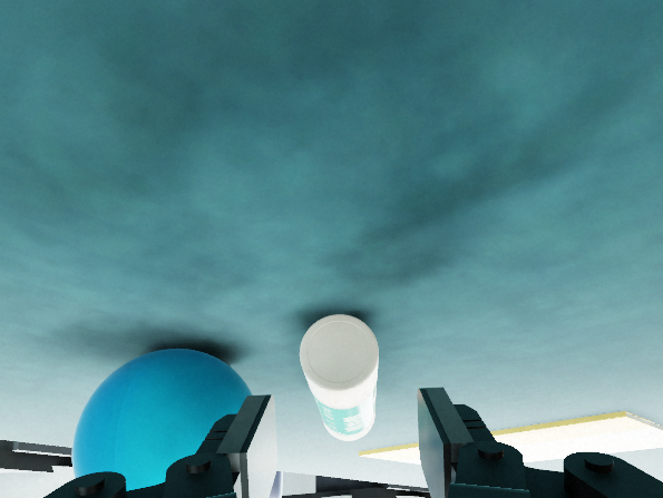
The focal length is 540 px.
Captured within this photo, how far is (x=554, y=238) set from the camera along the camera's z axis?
13.5 centimetres

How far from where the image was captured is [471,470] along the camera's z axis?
99mm

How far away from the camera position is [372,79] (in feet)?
0.288

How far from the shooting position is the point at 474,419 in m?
0.134

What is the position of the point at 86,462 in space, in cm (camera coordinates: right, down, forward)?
(-7.7, 6.7, 17.4)

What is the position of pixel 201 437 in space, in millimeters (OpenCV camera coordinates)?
(-41, 60, 175)

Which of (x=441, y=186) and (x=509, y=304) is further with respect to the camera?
(x=509, y=304)

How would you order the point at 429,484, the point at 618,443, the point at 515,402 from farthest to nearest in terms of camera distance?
1. the point at 618,443
2. the point at 515,402
3. the point at 429,484

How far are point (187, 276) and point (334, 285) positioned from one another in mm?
42

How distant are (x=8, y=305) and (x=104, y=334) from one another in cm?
3.4

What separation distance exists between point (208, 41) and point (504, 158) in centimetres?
6.0

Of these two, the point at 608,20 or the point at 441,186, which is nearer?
the point at 608,20

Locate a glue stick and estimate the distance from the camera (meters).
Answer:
(356,418), 0.208 meters

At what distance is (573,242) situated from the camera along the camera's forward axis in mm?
136

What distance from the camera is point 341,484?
0.826 m

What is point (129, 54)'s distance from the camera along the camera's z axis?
84 millimetres

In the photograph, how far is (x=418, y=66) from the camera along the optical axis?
0.085 metres

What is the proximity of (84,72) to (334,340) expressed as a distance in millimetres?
112
